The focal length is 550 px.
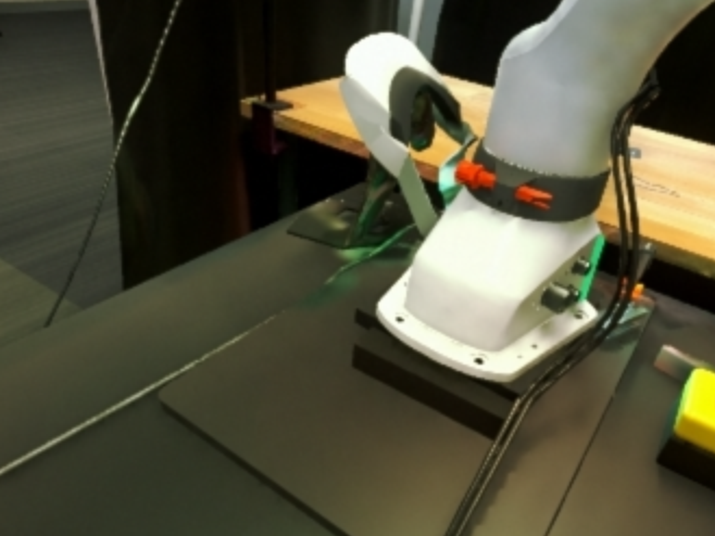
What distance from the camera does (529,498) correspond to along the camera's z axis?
37.8 centimetres

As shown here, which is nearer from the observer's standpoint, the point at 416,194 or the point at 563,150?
the point at 563,150

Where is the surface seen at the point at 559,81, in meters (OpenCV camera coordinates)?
(0.148, -0.135, 0.400)

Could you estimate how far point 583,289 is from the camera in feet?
1.670

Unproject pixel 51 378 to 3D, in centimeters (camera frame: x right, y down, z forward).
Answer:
(-25.3, 9.4, 47.0)

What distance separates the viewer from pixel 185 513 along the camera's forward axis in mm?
370

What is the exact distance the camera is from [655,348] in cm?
56.2

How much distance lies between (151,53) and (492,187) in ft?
2.271

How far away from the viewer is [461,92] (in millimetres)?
1340

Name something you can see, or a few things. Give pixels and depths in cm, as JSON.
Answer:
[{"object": "white curved shell", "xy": [409, 85], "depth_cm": 59.7}]

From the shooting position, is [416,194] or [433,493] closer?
[433,493]

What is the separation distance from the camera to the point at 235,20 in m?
1.066

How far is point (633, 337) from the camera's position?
1.818 ft

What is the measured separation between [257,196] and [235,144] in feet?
0.502

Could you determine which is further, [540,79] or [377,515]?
[540,79]

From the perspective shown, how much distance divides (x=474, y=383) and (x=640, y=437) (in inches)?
6.34

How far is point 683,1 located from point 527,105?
11.6 cm

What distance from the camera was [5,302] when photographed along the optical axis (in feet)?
6.237
